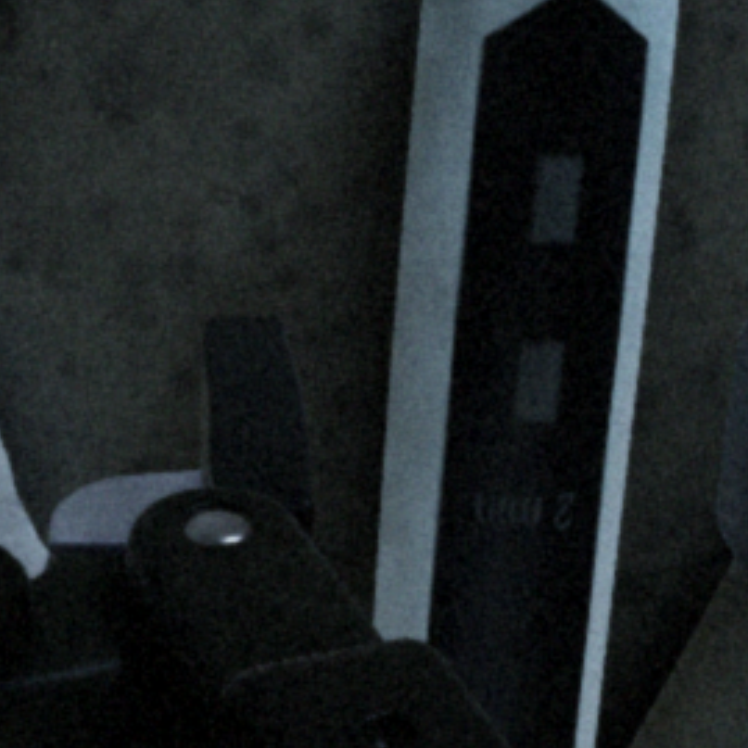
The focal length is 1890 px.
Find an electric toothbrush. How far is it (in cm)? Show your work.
Location: (557, 112)
Edge pixels: (392, 348), (636, 373)
Size in the image = sqrt((636 - 392)^2 + (373 - 348)^2) = 245 px
True size: about 2.4 cm
Depth = focal length * true size / size in the image = 1890 * 2.4 / 245 = 18.5 cm
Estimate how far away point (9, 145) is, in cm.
18.2
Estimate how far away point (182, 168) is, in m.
0.19
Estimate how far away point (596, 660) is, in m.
0.20
